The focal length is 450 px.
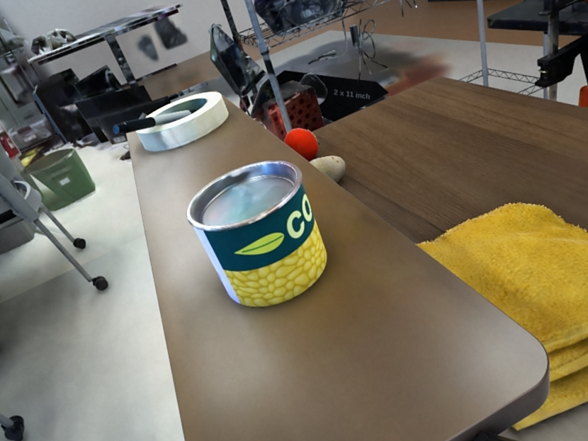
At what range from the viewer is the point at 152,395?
1355mm

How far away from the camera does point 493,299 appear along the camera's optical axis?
0.35 metres

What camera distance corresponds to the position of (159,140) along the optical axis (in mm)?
517

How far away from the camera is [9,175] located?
172.9 centimetres

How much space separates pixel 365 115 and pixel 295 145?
18.5cm

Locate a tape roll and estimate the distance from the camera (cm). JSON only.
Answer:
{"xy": [207, 116], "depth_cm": 52.0}

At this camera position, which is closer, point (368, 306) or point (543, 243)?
point (368, 306)

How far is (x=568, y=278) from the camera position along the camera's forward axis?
0.34 meters

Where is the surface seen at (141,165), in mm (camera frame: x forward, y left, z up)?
(507, 172, 62)

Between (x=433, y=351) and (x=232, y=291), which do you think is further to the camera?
(x=232, y=291)

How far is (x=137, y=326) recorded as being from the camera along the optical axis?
1658 mm

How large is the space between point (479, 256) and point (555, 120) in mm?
311

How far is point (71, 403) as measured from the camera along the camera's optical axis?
1.43 m

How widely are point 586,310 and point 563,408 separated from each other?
7.5 cm

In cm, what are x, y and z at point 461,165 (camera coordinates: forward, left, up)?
(55.3, -20.4, 6.7)

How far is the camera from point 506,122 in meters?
0.61

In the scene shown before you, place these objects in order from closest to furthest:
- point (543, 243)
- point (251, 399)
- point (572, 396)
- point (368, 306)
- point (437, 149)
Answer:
1. point (251, 399)
2. point (368, 306)
3. point (572, 396)
4. point (543, 243)
5. point (437, 149)

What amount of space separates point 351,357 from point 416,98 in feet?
2.15
